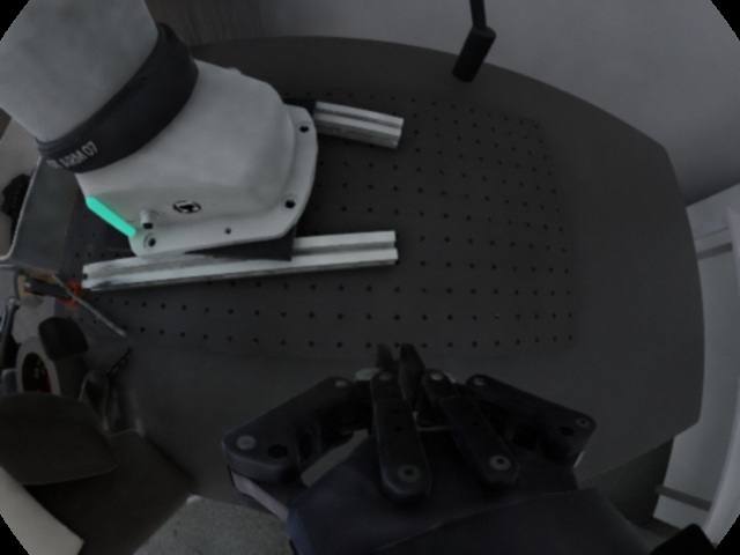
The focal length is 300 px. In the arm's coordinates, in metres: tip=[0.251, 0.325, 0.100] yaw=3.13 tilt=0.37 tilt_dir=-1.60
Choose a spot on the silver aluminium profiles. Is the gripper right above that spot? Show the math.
Silver aluminium profiles: at (169, 272)
Going straight down, the gripper lands at: (372, 348)
Gap right in the picture: about -0.188 m
Gap up in the picture: about 0.053 m
Picture right, in the arm's axes = (cos(yaw), sin(yaw)) = (cos(3.13), sin(3.13)) = (-1.000, 0.012)
Picture up, in the arm's axes = (-sin(yaw), cos(yaw)) = (-0.012, -1.000)
Move = gap right * picture right + gap up * picture up = -0.188 * (-1.000, 0.012) + 0.053 * (-0.012, -1.000) = (0.187, -0.055) m
Goal = tip + move = (0.251, 0.325) + (0.187, -0.055) = (0.438, 0.270) m
Distance to move = sqrt(0.187^2 + (-0.055)^2) = 0.195 m
Lined up (within 0.02 m)? 0.195 >= 0.02, so no
